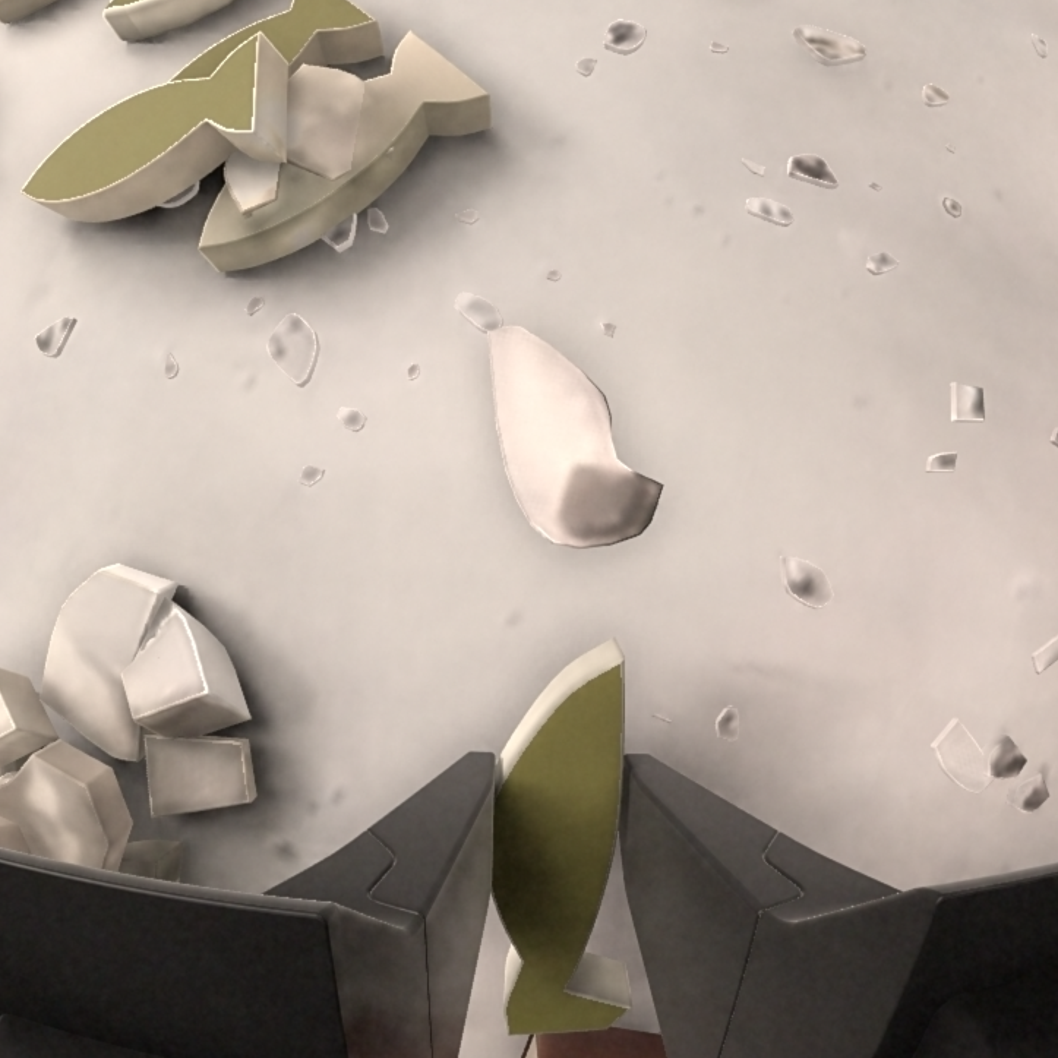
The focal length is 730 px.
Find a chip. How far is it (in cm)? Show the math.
Position in the image: (559, 476)
Edge pixels: (487, 337), (620, 541)
Span in the image = sqrt((620 - 487)**2 + (541 - 337)**2) = 244 px
Actual span ~ 4.1 cm
Depth = focal length * actual span / span in the image = 730 * 4.1 / 244 = 12.3 cm
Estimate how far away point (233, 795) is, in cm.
11.5
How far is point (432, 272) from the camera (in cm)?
12.5
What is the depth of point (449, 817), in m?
0.078
